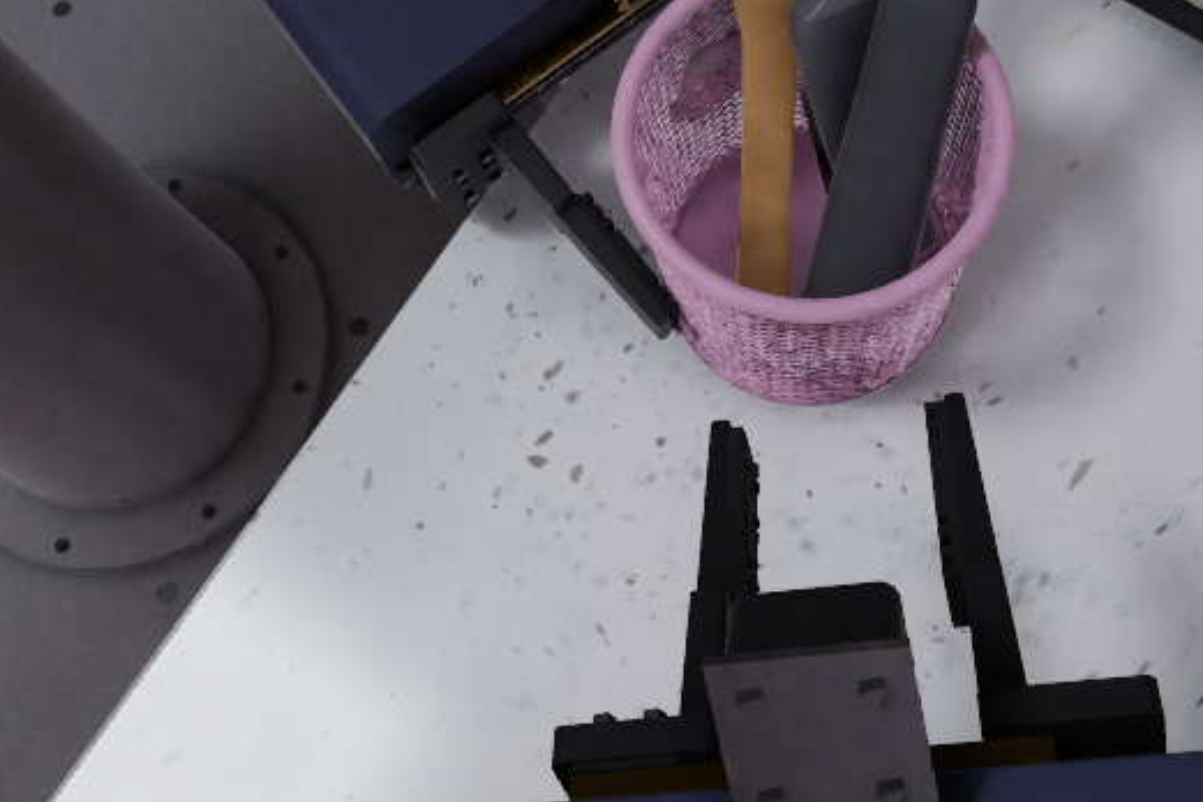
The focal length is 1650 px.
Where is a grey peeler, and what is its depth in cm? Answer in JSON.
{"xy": [922, 68], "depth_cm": 35.2}
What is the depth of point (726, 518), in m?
0.288
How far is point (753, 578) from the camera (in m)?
0.289
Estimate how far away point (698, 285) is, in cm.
34.0
